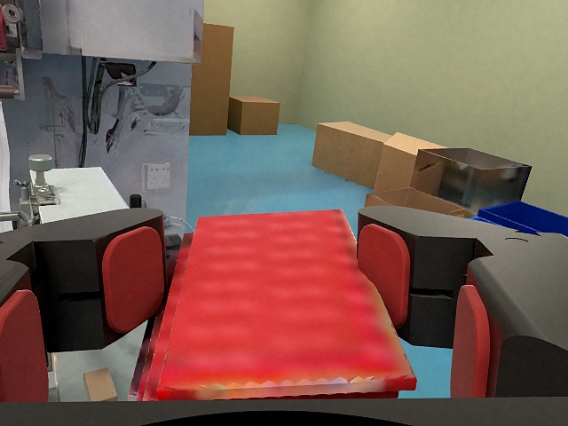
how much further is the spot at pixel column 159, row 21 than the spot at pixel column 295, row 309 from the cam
87.8 cm

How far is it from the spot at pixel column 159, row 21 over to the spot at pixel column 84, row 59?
32.8 cm

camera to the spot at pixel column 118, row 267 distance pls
14.4 cm

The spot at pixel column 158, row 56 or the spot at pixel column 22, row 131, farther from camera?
the spot at pixel column 22, row 131

